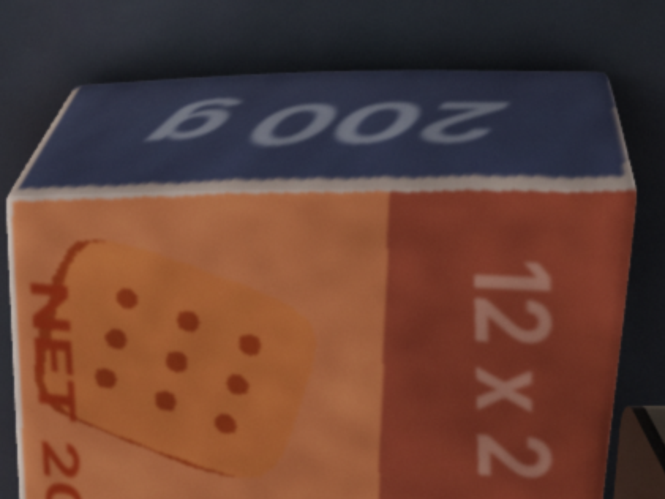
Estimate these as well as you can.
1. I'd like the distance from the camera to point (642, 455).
Roughly 5.9 in
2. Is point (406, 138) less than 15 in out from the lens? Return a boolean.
True
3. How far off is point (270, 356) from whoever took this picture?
Roughly 7.0 in
